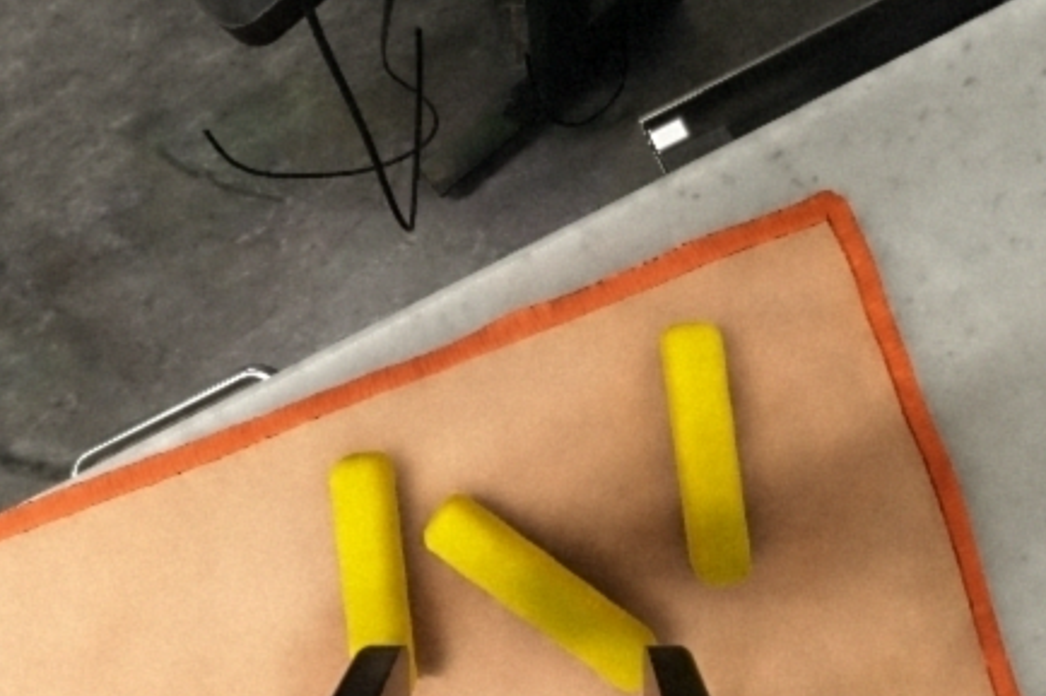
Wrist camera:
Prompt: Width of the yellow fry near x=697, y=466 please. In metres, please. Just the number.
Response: 0.011

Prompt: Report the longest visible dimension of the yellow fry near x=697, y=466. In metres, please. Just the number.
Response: 0.052

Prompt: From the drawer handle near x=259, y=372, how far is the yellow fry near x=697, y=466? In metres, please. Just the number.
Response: 0.201

